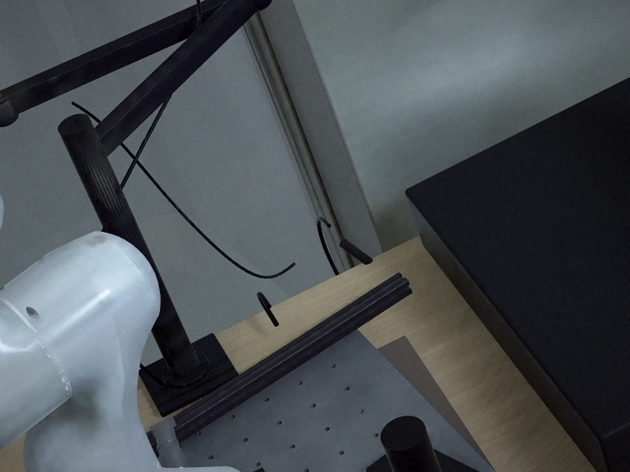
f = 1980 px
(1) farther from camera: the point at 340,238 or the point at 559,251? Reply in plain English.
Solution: My answer is the point at 340,238.
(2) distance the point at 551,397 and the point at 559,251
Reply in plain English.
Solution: I get 0.17 m.
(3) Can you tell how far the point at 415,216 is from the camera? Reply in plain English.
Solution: Maybe 2.18 m.
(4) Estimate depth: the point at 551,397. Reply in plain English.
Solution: Somewhere near 1.94 m.
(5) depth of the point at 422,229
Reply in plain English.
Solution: Somewhere near 2.18 m.
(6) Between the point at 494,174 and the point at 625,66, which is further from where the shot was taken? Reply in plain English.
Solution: The point at 625,66 is the farther one.
